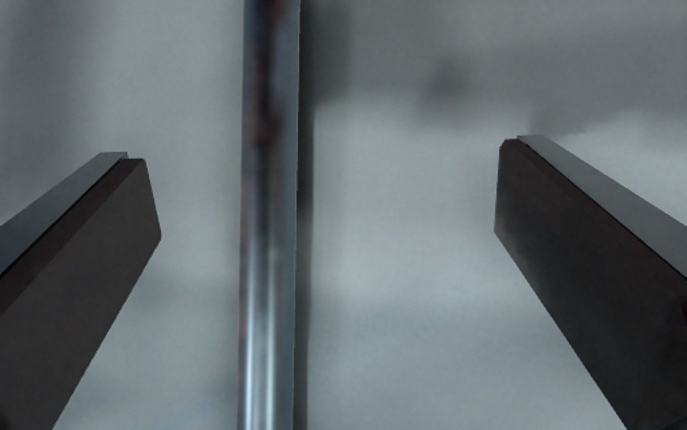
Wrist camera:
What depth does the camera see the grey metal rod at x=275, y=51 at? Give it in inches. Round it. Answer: Depth: 4 in.
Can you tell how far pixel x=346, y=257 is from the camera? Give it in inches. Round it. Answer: Looks like 4 in.
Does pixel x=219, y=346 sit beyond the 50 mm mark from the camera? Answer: Yes.
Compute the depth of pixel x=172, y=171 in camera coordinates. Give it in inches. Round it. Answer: Roughly 5 in.
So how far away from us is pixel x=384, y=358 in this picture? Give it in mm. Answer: Pixel x=384, y=358 sits about 110 mm away.
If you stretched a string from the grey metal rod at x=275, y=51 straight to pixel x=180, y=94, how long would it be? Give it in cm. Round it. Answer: They're about 3 cm apart.
